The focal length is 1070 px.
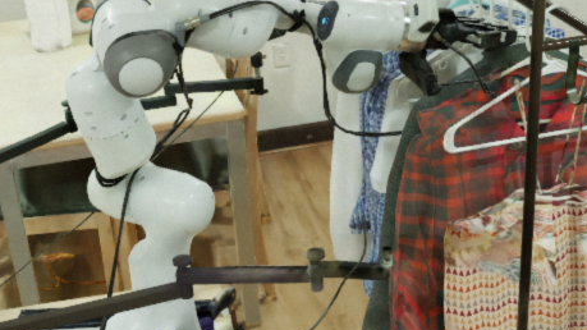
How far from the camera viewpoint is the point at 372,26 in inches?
69.70

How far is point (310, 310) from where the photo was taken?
142.66 inches

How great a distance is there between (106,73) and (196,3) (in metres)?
0.177

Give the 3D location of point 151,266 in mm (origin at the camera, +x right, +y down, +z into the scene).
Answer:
(-254, 183, 1934)

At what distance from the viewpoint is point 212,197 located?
74.52 inches

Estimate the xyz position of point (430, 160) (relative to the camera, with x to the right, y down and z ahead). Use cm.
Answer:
(24.2, -0.8, 186.8)

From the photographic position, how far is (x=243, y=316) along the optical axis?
11.851 ft

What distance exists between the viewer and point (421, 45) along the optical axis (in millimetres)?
1814

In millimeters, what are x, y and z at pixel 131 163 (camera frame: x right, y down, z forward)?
(-272, -3, 1811)

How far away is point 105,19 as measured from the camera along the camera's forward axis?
1.708 meters

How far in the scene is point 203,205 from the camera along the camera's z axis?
6.105ft

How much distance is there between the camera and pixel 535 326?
1.987 metres

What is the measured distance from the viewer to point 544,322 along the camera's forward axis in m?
1.978

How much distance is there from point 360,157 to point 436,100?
1.490 ft
